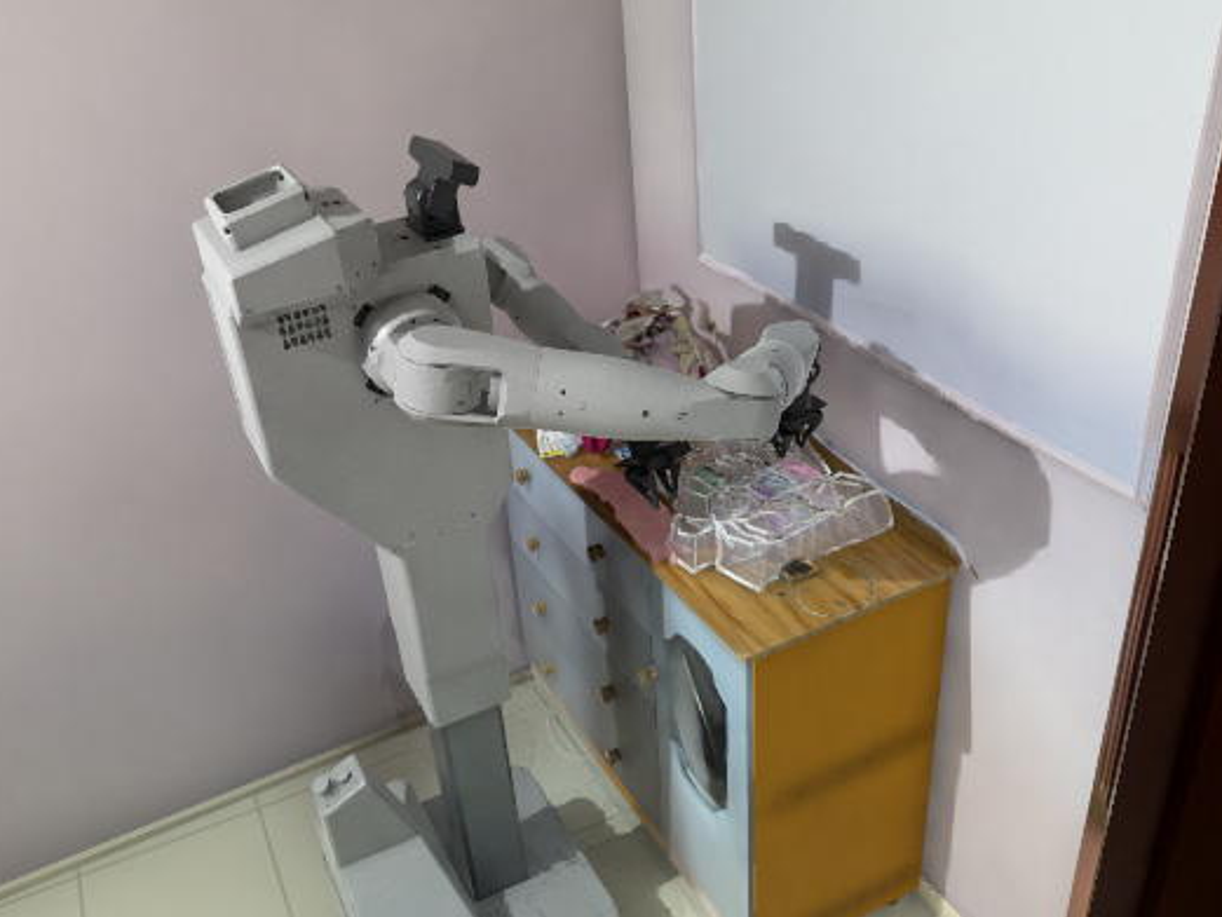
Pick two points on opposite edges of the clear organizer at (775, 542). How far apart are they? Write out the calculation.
Real span ≈ 34.5 cm
Opposite edges: (715, 566), (886, 496)
Apparent span = sqrt((886 - 715)^2 + (566 - 496)^2) = 185 px
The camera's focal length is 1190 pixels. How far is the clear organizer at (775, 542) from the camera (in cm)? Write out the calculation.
Distance = focal length * real span / apparent span = 1190 * 34.5 / 185 = 221.9 cm
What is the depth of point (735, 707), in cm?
209.7
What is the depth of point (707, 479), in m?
2.268
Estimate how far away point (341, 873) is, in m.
2.263
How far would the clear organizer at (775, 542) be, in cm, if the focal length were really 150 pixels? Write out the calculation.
Distance = focal length * real span / apparent span = 150 * 34.5 / 185 = 28.0 cm
